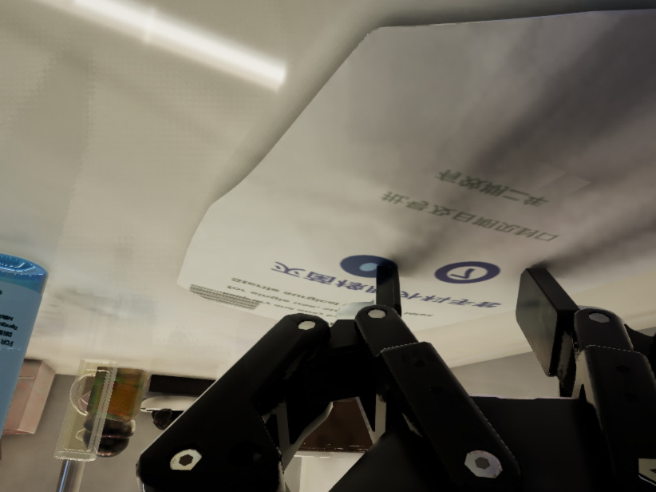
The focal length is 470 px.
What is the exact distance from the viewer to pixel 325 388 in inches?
4.73

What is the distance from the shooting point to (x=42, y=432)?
52.7cm

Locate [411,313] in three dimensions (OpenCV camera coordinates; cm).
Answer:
(3.9, 3.2, 21.6)

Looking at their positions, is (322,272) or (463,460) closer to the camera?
(463,460)

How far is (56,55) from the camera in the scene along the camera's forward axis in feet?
0.32

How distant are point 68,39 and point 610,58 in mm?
97

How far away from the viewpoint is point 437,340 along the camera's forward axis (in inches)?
12.08

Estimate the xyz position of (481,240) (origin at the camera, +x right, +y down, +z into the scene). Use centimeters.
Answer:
(4.6, -0.1, 13.9)

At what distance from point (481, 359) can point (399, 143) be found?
0.30 m

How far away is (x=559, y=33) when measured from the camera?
0.07 m

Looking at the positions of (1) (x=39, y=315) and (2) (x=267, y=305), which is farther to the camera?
(1) (x=39, y=315)

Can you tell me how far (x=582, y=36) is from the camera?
7.1cm

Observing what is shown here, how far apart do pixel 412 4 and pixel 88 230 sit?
0.14 meters

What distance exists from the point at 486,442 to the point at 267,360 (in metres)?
0.05

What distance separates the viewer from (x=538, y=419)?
8.9cm

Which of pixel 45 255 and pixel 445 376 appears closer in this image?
pixel 445 376

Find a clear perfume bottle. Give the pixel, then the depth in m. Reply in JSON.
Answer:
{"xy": [76, 427], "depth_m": 0.413}

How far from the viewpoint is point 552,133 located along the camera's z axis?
92 millimetres
